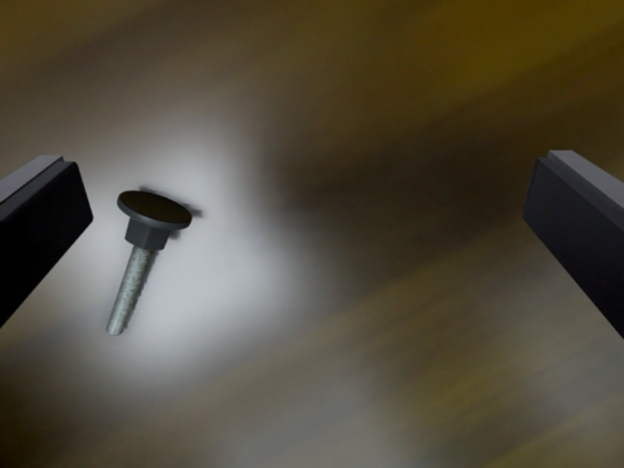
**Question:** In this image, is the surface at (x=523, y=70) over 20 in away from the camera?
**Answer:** no

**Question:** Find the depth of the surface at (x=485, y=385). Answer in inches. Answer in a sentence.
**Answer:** I'd estimate 11.5 in.

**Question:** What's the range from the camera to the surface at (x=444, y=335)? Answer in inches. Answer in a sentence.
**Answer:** It's 11.2 in away.

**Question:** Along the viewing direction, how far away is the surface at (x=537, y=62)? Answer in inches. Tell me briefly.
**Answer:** Approximately 10.6 in.

